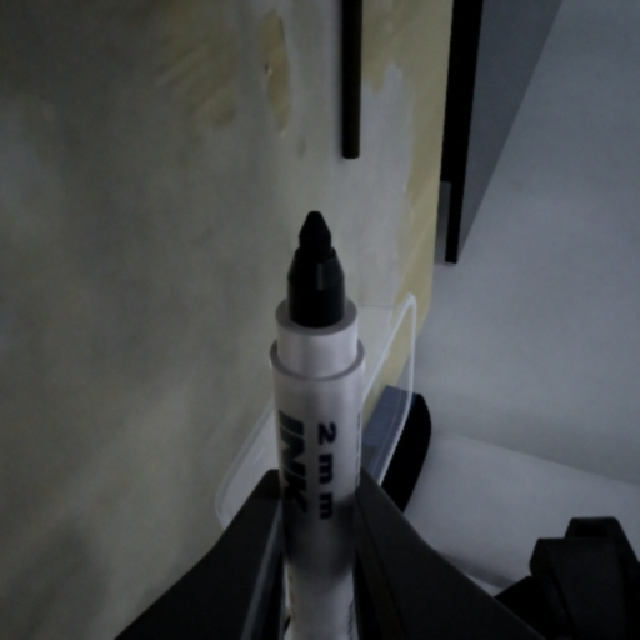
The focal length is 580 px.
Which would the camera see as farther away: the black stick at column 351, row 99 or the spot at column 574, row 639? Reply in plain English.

Of the black stick at column 351, row 99 and the spot at column 574, row 639, the one with the larger depth is the black stick at column 351, row 99.

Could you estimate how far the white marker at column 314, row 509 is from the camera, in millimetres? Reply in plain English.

From the lens, the white marker at column 314, row 509 is about 96 mm away.

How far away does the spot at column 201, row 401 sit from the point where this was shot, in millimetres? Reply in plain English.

From the viewpoint of this photo, the spot at column 201, row 401 is 233 mm away.

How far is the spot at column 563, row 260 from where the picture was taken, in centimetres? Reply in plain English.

The camera is separated from the spot at column 563, row 260 by 80 cm.

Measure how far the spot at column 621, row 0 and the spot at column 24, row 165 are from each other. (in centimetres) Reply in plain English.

Straight-line distance, the spot at column 621, row 0 to the spot at column 24, row 165: 194 cm.

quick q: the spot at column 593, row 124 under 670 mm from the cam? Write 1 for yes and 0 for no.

0

